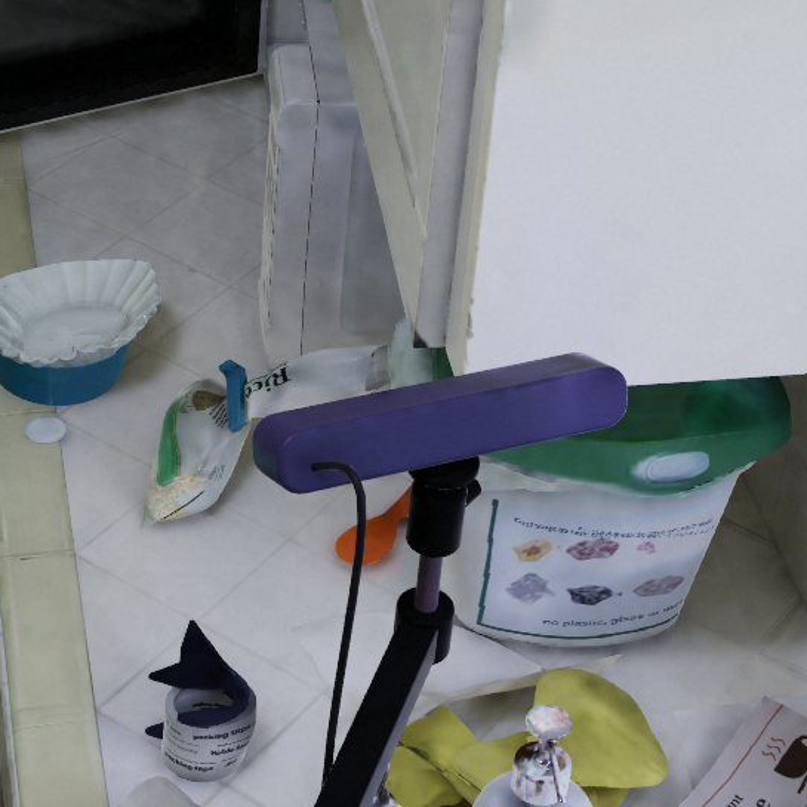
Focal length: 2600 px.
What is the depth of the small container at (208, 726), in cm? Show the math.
Real size ≈ 8.0 cm
Edges: (159, 669), (240, 763)
Size in pixels = √((240 - 159)² + (763 - 669)²) = 124 px
Distance from the camera = focal length · real size / size in pixels = 2600 · 8.0 / 124 = 167.7 cm
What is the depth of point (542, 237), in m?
1.41
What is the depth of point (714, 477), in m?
1.67
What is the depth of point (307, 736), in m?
1.72
